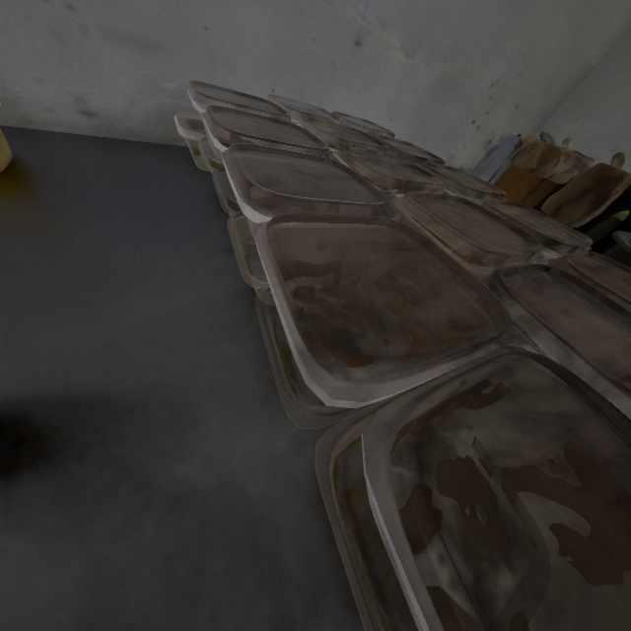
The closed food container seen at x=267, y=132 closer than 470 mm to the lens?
Yes

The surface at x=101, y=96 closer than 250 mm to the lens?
No

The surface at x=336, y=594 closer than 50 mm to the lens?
No

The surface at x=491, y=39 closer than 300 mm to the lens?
No

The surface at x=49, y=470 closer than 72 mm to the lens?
No

